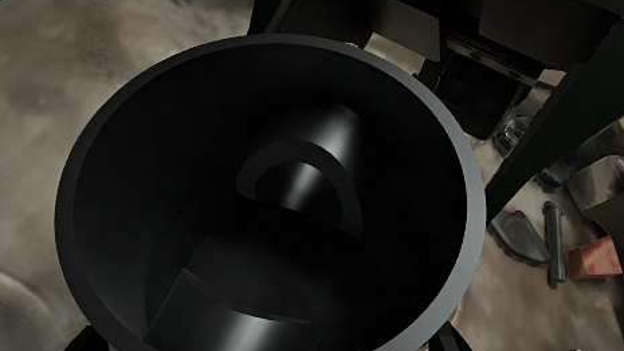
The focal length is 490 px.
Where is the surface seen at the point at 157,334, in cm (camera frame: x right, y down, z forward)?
(-4.1, 4.2, 12.7)

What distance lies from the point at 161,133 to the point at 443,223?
9.2 cm

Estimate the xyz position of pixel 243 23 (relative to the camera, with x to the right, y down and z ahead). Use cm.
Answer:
(-4.5, -9.9, 32.0)

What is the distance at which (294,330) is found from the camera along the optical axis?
0.429ft

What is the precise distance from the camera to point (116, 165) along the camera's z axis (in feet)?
0.466

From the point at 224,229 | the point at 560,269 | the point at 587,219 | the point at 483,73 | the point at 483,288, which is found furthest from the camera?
the point at 587,219

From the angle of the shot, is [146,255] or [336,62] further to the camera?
[146,255]

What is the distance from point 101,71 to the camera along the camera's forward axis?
10.36 inches

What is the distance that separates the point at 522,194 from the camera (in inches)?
13.84

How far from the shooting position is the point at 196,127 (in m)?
0.169

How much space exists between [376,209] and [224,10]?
19.0 cm

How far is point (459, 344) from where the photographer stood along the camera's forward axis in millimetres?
123

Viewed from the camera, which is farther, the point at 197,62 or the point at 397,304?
the point at 397,304

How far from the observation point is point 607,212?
35.0 centimetres

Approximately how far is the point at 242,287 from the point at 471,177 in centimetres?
10.5

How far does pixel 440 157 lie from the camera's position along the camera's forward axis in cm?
13.9

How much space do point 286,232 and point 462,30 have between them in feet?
0.427
